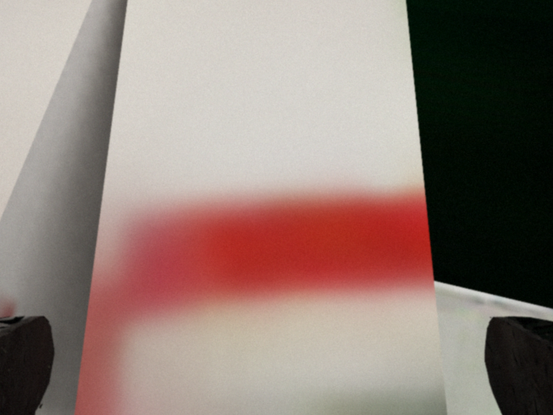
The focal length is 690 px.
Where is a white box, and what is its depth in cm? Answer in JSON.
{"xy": [237, 4], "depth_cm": 15.0}
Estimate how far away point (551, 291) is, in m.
0.401
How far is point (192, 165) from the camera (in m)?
0.133
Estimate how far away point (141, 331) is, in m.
0.119
